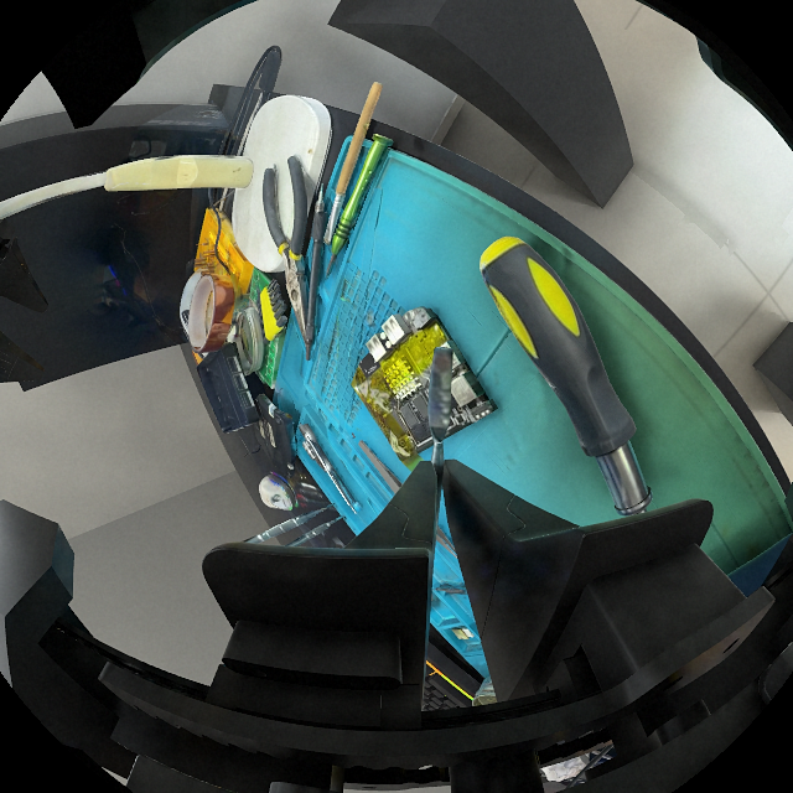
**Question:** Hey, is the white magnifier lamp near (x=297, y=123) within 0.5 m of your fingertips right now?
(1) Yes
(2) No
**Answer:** 1

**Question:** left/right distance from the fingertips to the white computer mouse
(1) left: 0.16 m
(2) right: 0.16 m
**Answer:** 1

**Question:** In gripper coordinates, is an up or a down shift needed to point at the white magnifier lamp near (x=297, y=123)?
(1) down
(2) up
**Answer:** 2

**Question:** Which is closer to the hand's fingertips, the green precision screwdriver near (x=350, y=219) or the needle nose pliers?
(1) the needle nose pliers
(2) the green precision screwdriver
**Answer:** 2

